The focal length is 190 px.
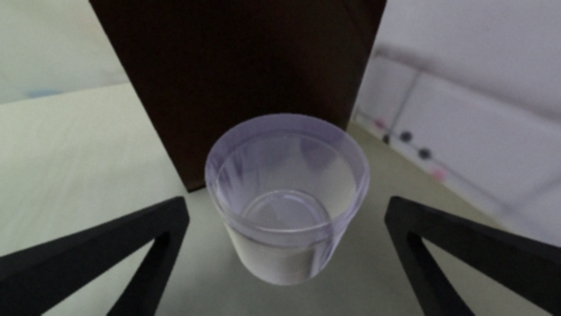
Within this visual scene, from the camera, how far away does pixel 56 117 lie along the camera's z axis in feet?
0.893

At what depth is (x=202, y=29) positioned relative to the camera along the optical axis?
107 mm

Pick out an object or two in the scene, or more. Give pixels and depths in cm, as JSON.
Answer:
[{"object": "short clear plastic jar", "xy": [285, 192], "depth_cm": 8.0}]

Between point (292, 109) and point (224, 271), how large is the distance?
0.457 feet

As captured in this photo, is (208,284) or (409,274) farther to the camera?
(208,284)

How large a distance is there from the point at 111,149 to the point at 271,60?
8.73 inches

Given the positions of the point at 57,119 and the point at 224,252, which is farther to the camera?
the point at 57,119

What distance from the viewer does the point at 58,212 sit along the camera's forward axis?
0.165 meters

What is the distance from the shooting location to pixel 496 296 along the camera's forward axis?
12.3 cm

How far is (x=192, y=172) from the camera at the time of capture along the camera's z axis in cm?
16.6

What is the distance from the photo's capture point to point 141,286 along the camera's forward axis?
0.061 metres

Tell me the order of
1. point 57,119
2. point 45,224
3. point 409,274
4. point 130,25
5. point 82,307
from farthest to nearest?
point 57,119 > point 45,224 > point 82,307 > point 130,25 > point 409,274

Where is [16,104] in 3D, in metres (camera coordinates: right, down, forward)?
(-0.418, -0.084, 0.299)

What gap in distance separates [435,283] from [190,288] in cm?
13.6

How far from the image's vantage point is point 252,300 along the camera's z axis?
0.398ft

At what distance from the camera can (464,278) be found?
13.0cm

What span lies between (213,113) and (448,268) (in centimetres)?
20.4

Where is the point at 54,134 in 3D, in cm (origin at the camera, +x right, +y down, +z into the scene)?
(-29.4, -3.1, 24.5)
